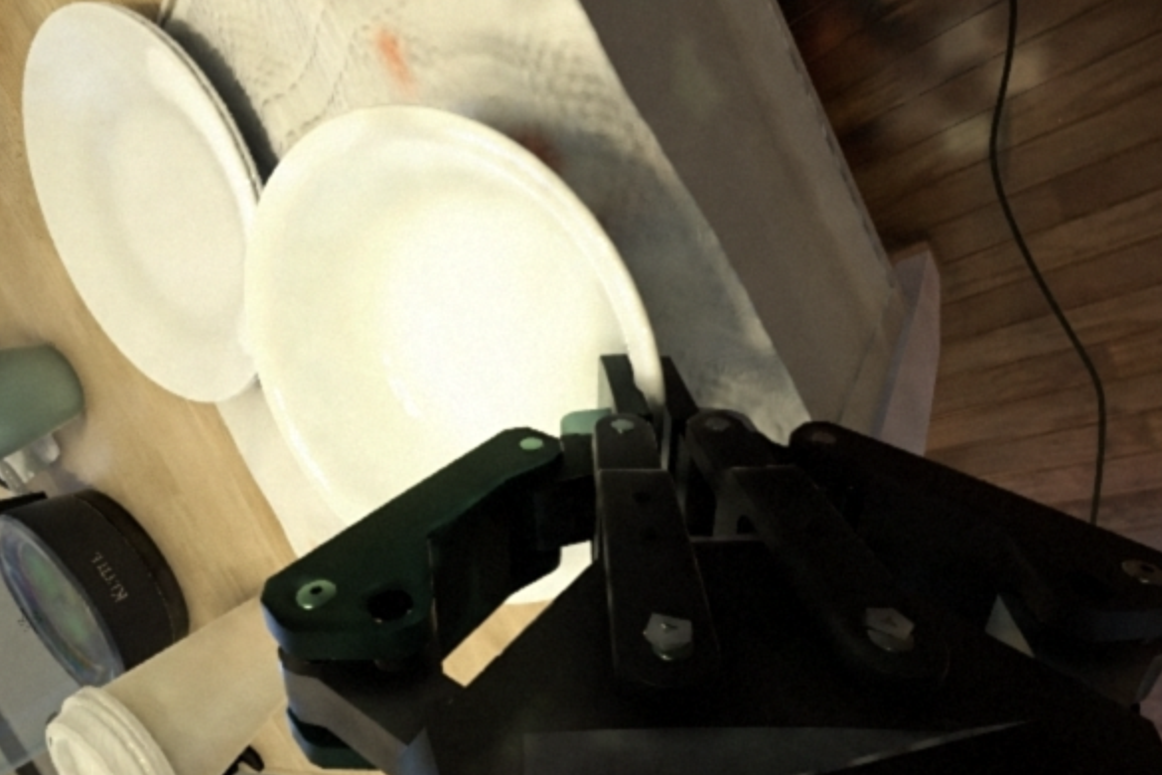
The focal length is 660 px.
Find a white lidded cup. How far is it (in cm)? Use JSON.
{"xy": [229, 690], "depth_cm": 35.2}
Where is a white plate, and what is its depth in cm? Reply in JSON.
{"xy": [144, 257], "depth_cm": 33.4}
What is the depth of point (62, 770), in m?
0.34
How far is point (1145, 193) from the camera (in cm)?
81.1
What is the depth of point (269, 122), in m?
0.25
